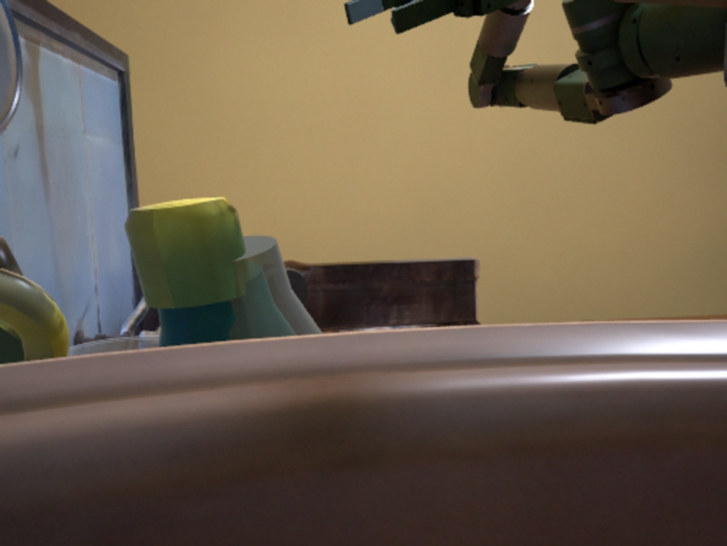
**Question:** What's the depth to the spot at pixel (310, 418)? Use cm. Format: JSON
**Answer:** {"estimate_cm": 6.1}

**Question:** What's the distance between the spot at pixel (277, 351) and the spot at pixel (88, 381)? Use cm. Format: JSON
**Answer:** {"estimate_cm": 1.8}

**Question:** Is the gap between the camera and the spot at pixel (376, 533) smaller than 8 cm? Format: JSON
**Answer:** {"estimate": true}

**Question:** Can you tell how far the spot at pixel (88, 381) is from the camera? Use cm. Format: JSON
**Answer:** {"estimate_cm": 6.4}

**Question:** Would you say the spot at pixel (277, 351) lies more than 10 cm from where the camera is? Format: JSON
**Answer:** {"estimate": false}

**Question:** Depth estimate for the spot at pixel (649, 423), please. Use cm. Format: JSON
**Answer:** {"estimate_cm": 6.3}

